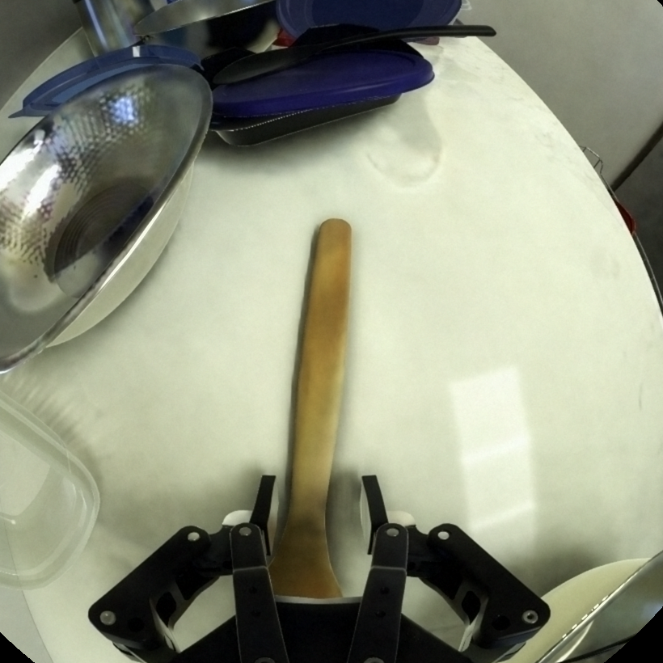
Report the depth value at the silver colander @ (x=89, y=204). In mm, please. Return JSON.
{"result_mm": 213}
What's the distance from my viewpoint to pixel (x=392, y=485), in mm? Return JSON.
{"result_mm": 159}
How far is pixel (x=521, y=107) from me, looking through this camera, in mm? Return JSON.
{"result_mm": 250}
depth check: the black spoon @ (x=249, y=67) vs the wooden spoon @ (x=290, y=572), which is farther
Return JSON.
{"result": "black spoon"}
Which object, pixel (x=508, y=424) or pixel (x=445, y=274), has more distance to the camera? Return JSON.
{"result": "pixel (x=445, y=274)"}
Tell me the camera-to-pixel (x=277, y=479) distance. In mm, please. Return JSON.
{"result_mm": 160}
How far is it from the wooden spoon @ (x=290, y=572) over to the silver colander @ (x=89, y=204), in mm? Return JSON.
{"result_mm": 329}
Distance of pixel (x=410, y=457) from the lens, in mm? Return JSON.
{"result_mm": 163}
